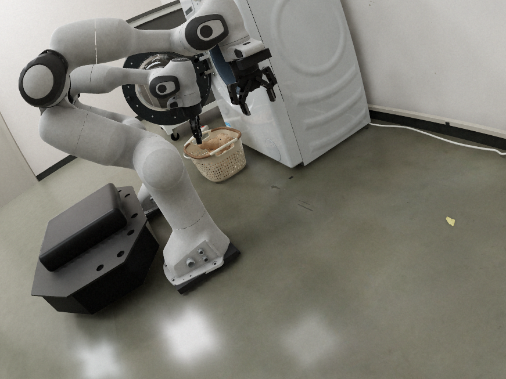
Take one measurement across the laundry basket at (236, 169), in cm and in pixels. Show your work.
Actual size ≈ 23.6 cm
Edge pixels: (196, 166), (241, 139)
Size in pixels = √((241 − 196)² + (166 − 139)²) = 52 px
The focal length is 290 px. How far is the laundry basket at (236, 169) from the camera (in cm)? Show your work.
Distance from the camera = focal length × actual size / size in pixels = 290 × 23.6 / 52 = 131.6 cm
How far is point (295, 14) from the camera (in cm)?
90.4
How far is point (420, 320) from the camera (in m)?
0.426
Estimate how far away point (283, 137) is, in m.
1.007
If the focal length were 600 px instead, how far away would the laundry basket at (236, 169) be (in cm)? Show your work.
Distance from the camera = focal length × actual size / size in pixels = 600 × 23.6 / 52 = 272.3 cm
